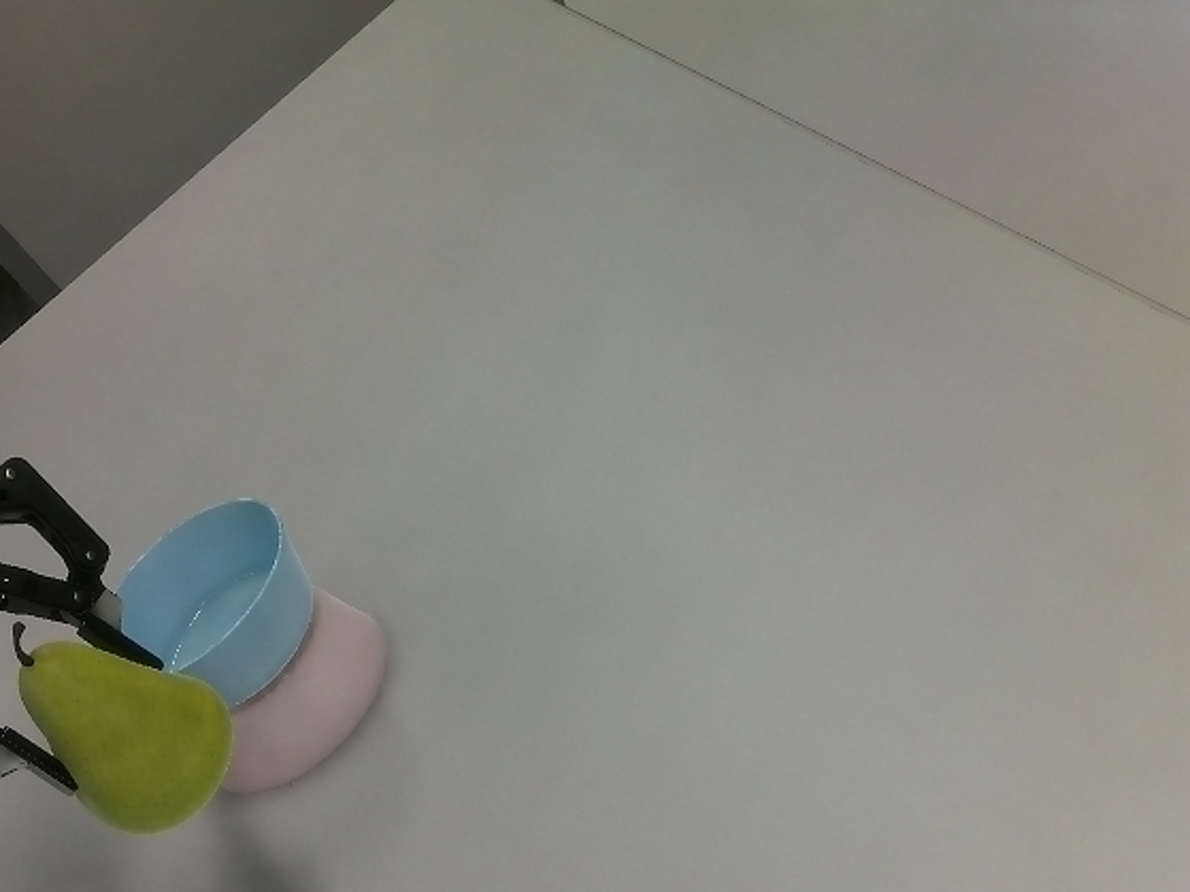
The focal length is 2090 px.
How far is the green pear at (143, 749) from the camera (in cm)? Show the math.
Physical size ≈ 8.1 cm
Edge pixels: (30, 714), (223, 775)
Apparent size = √((223 − 30)² + (775 − 714)²) = 202 px
Distance from the camera = focal length × physical size ÷ apparent size = 2090 × 8.1 ÷ 202 = 83.8 cm
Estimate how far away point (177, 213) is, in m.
1.64
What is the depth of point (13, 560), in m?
1.40
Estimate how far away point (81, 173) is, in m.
2.15
